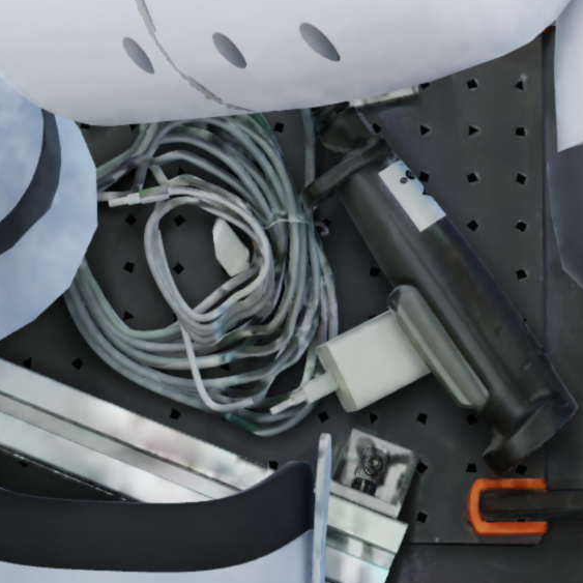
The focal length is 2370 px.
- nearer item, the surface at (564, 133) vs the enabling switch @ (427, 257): the surface at (564, 133)
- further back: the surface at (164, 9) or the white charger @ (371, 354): the white charger @ (371, 354)
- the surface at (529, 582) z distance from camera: 1203 mm
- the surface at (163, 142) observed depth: 1219 mm
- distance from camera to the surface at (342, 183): 1184 mm
